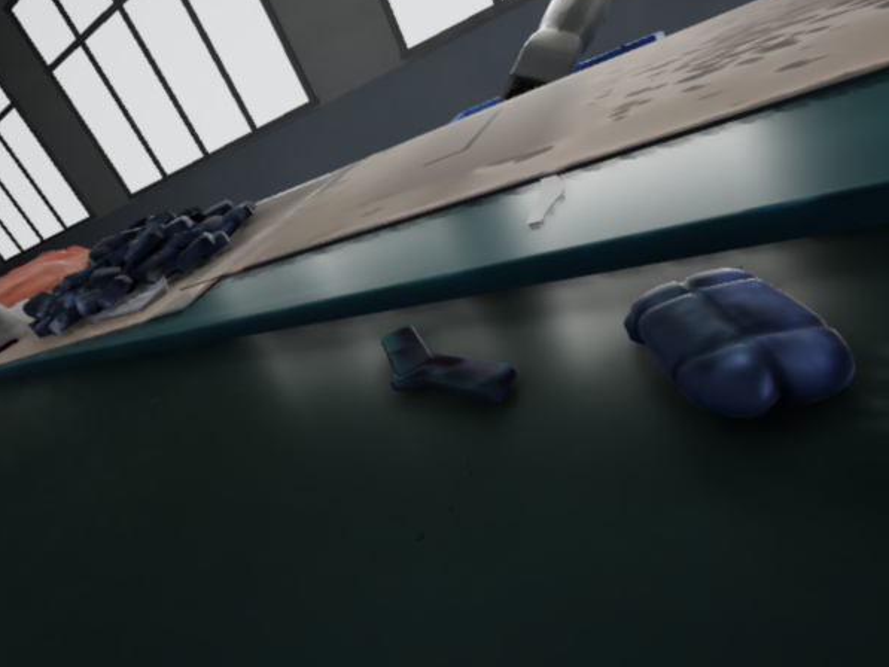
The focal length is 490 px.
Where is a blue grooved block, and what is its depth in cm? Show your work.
Location: (731, 341)
Endpoints: (679, 283), (800, 404)
Apparent size = √((800 - 679)² + (404 - 283)²) = 171 px
Real size ≈ 4.2 cm
Distance = focal length · real size / apparent size = 490 · 4.2 / 171 = 12.0 cm
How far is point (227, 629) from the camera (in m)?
0.124
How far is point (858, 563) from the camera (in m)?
0.081
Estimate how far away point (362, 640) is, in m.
0.106
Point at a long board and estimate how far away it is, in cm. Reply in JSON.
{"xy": [571, 131], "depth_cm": 32.7}
